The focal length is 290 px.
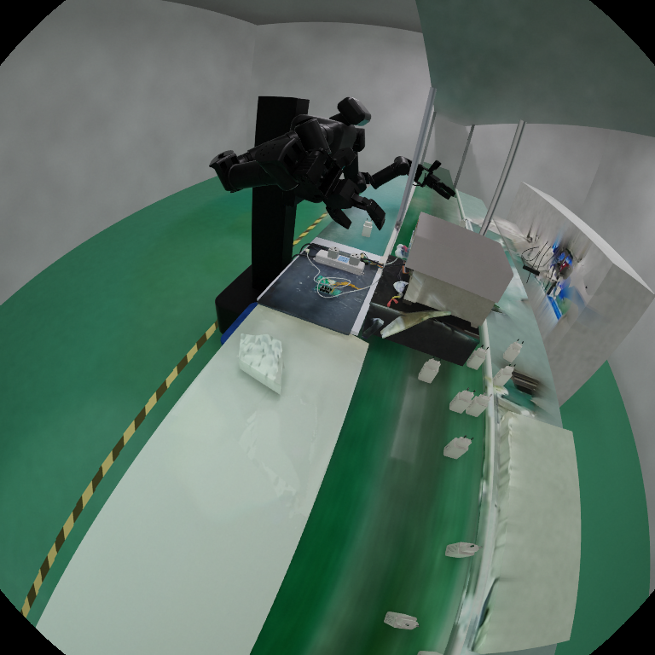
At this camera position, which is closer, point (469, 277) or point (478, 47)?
point (478, 47)

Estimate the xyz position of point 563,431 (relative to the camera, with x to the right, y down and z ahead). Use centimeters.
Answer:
(67.1, 29.7, 59.1)

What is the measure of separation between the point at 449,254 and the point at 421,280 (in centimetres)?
10.7

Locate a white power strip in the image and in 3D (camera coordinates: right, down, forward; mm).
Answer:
(344,264), at (59, -223, 1011)

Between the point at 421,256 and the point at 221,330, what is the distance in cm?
125.7

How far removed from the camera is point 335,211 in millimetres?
745

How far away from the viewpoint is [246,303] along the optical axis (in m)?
1.493

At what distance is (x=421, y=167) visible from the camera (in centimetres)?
129.9

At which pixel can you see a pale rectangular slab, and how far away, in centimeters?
(536, 547), 36.9 centimeters

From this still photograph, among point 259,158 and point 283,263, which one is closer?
point 259,158

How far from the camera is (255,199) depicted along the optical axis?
48.38 inches

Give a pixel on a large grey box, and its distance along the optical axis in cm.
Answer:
(438, 249), 64.7 cm

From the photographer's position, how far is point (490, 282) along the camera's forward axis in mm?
645

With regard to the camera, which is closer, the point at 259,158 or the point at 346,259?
the point at 259,158

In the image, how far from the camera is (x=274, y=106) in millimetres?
914

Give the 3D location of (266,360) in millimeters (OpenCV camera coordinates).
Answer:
(-140, 76, 652)

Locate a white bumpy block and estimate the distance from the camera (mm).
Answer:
(254,362), 644 mm

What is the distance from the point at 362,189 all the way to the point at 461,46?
1.116 m

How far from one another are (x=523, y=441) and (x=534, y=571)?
0.330m

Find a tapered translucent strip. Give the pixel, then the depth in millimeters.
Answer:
[389,331], 766 millimeters

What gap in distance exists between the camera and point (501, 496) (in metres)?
0.490

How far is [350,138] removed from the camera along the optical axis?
1002 millimetres

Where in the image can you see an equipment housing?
[418,292]
